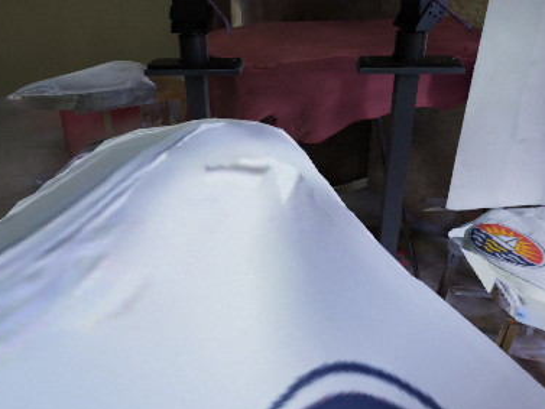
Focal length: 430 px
<question>please estimate depth for the point at (x=537, y=6)
(1) 155.8 cm (2) 88.2 cm (3) 49.9 cm</question>
<answer>2</answer>
<question>Estimate how far from the lens the white shirt near (x=532, y=91) is.
(1) 35.1 cm (2) 58.7 cm (3) 98.4 cm (4) 20.9 cm</question>
<answer>3</answer>
<question>Tell me the distance between the camera and the point at (x=240, y=311).
(1) 16.7 cm (2) 11.5 cm (3) 7.9 cm</question>
<answer>1</answer>
<question>Would the point at (x=305, y=181) be farther from the viewpoint than the point at (x=356, y=364)?
(1) No (2) Yes</question>
<answer>2</answer>
<question>camera to the point at (x=201, y=356) distance pls
(1) 14.9 cm (2) 7.7 cm</question>
<answer>1</answer>
